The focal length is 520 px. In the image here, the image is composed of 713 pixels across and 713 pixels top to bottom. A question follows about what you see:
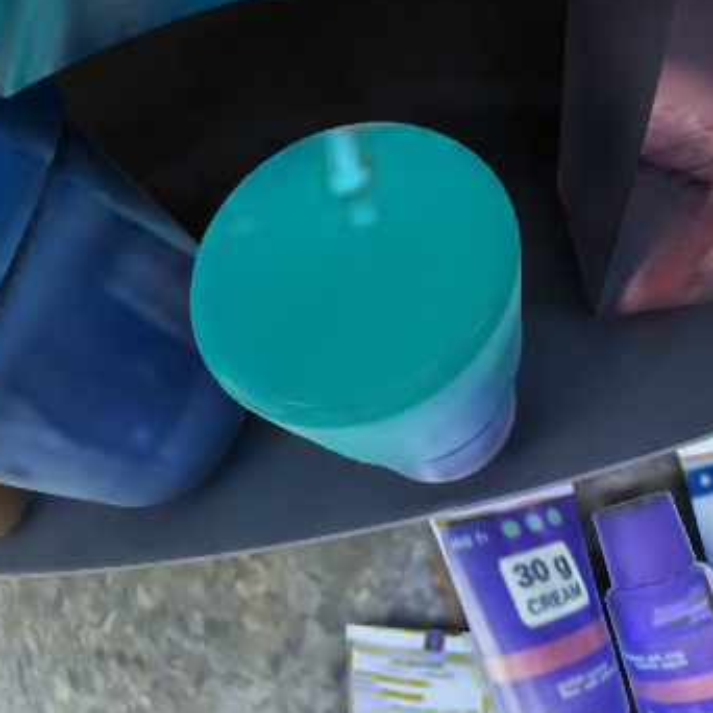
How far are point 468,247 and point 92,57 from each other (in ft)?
0.80

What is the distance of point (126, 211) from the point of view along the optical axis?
0.07 meters

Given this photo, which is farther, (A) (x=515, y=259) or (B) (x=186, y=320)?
(B) (x=186, y=320)

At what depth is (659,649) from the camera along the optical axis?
0.10 m

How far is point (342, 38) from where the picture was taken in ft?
0.46

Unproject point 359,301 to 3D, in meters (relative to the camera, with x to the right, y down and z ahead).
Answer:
(0.000, -0.004, 0.040)

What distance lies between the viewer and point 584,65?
0.06 metres

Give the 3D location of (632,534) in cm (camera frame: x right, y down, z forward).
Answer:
(6.7, 4.5, 11.0)

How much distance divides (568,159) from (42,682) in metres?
0.28

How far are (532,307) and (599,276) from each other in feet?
0.06

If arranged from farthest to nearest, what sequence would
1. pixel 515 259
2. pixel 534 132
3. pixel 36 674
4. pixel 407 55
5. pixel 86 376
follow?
pixel 36 674
pixel 407 55
pixel 534 132
pixel 86 376
pixel 515 259

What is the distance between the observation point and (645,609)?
0.10m

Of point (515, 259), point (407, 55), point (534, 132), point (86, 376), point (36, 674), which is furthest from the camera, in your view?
point (36, 674)

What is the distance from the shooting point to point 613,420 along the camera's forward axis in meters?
0.08

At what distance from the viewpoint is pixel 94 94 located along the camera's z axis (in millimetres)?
177

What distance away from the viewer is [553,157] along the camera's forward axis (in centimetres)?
10.5

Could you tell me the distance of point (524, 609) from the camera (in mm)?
110

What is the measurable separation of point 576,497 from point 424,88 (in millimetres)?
124

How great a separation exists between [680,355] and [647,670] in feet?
0.27

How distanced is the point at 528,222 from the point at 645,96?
6.1 cm

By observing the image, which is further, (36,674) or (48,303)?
(36,674)

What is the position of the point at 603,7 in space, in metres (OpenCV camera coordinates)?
(0.026, -0.041, 0.045)

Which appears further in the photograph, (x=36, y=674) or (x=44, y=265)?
(x=36, y=674)
